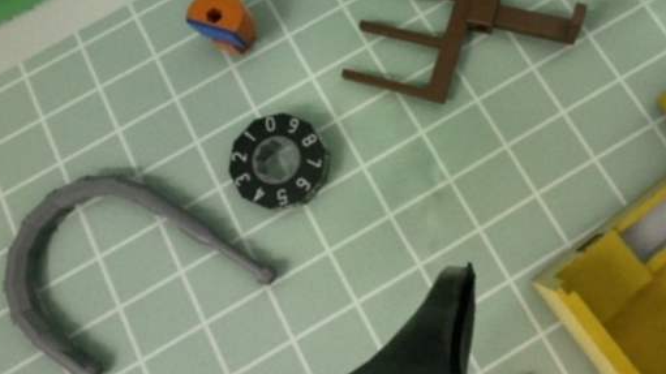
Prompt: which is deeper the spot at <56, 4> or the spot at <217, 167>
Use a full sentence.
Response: Between the spot at <56, 4> and the spot at <217, 167>, the one lying at greater depth is the spot at <56, 4>.

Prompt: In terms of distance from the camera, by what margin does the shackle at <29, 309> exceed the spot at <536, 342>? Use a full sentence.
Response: Subtracting the depth of the spot at <536, 342> from that of the shackle at <29, 309> gives 94 mm.

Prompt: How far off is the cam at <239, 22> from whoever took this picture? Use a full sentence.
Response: The camera is separated from the cam at <239, 22> by 313 mm.

